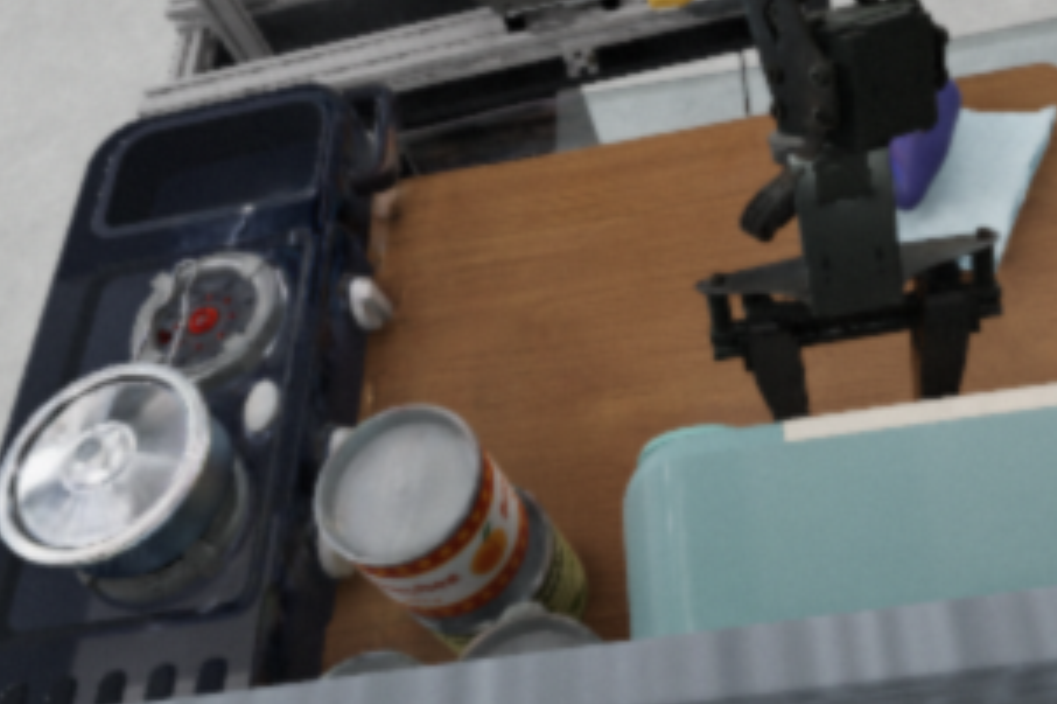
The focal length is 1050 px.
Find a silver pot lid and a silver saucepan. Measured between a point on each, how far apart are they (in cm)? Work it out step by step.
Silver pot lid: pixel (110, 450), depth: about 46.1 cm
Silver saucepan: pixel (169, 534), depth: about 44.9 cm
Gap across the image: about 4.8 cm
Depth gap = 46.1 - 44.9 = 1.2 cm
Total distance = sqrt(gap across the image^2 + depth gap^2) = sqrt(4.8^2 + 1.2^2) = 4.9 cm
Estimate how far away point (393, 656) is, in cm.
41.4
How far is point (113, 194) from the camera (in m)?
0.618
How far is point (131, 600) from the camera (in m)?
0.469
